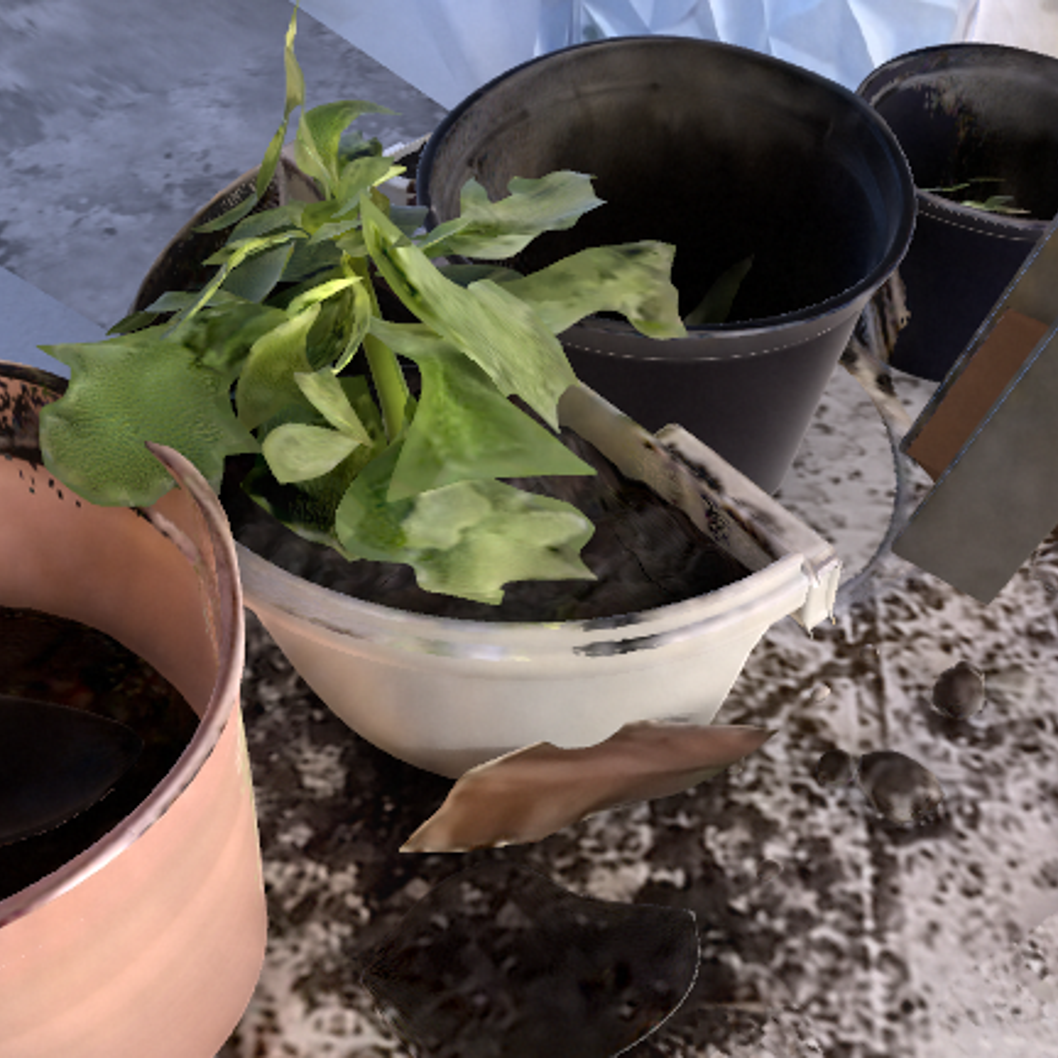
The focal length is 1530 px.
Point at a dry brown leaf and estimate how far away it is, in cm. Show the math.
Position in the image: (481, 811)
Edge pixels: (411, 835), (731, 725)
Size in the image = √((731 - 411)² + (835 - 725)²) = 338 px
True size ≈ 9.1 cm
Distance from the camera = focal length × true size / size in the image = 1530 × 9.1 / 338 = 41.2 cm
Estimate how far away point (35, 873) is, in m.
0.339
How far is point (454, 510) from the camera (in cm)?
32.6
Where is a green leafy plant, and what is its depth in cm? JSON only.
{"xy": [348, 483], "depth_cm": 33.5}
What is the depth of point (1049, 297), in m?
0.374
